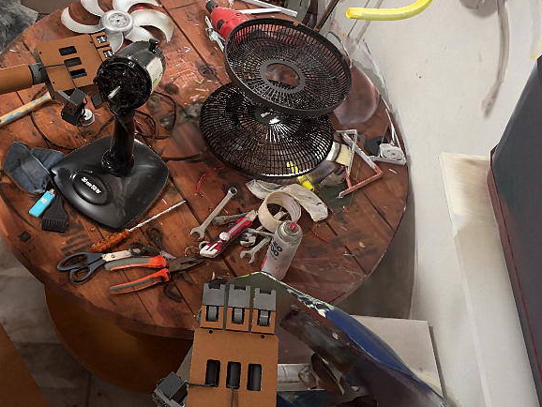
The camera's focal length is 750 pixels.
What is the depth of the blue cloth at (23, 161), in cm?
170.3
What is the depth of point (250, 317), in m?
1.425
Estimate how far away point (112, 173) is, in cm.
163.1
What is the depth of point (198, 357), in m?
1.024
